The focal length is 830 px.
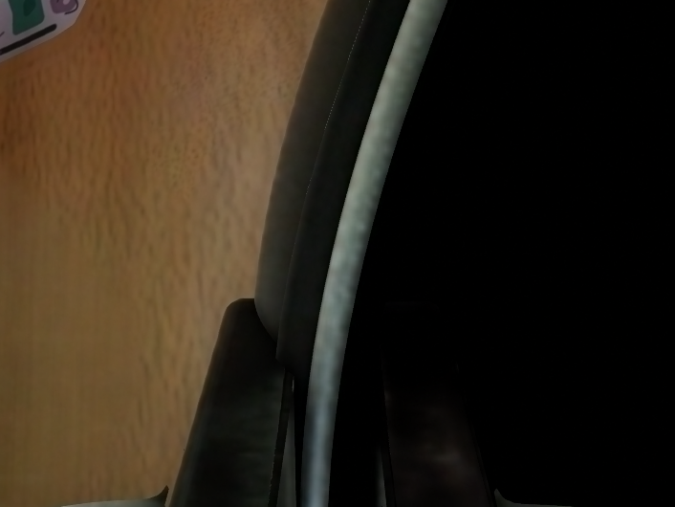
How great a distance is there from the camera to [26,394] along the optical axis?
0.154m

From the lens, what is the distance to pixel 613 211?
3.41 inches

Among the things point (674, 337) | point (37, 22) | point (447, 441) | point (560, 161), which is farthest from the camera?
point (37, 22)

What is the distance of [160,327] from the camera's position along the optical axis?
5.69 inches

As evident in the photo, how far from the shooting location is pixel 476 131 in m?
0.095

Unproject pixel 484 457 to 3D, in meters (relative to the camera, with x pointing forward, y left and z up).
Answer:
(0.109, -0.019, -0.027)

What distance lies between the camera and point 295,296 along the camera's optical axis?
0.206 ft

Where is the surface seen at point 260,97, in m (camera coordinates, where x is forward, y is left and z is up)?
(0.147, 0.014, 0.028)

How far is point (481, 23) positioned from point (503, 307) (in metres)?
0.036

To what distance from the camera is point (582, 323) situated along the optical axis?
8.7 centimetres

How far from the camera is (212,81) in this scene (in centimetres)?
15.3

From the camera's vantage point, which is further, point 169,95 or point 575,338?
point 169,95

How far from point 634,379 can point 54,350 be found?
10.9 centimetres

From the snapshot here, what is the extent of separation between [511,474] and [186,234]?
0.070 metres

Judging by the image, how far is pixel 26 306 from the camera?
0.159 m

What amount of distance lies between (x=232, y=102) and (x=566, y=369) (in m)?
0.085

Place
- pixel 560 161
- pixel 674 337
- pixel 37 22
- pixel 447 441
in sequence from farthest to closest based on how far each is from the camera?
pixel 37 22
pixel 560 161
pixel 674 337
pixel 447 441

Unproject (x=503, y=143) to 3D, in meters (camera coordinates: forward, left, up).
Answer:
(0.098, -0.020, 0.013)

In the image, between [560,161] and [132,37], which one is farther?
[132,37]

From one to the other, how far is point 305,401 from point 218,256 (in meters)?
0.082

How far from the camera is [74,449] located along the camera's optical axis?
14.6 cm
